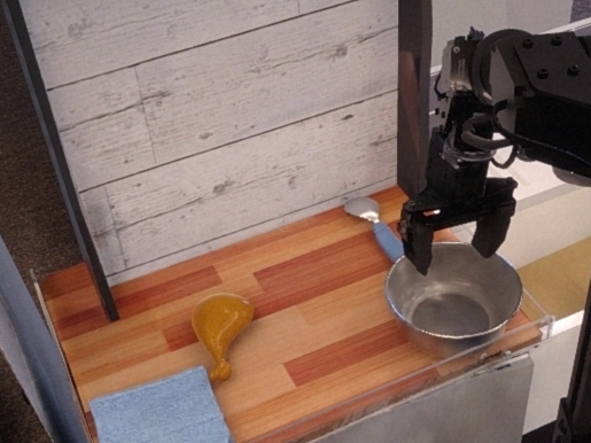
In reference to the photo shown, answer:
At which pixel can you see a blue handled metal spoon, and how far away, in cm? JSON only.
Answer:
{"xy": [368, 206], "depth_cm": 90.4}

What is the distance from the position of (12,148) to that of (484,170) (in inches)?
59.09

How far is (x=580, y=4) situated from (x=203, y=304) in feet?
5.84

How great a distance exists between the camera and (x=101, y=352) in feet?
2.64

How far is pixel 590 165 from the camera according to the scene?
0.36m

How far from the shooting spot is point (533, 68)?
360mm

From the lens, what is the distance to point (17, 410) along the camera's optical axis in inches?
56.07

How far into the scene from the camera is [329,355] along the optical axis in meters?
0.78

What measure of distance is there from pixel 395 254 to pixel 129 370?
27.1cm

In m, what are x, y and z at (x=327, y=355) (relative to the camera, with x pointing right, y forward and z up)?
(0.028, 0.784, -0.117)

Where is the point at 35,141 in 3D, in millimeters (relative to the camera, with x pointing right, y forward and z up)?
(-569, 1981, 174)

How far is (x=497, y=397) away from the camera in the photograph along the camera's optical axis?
798 millimetres

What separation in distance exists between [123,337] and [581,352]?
19.10 inches

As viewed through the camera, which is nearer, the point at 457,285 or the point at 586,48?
the point at 586,48

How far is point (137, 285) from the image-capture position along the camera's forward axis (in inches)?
34.15

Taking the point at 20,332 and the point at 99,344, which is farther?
the point at 20,332

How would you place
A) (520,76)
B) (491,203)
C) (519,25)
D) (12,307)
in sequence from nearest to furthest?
(520,76), (491,203), (12,307), (519,25)

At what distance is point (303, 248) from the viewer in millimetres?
890
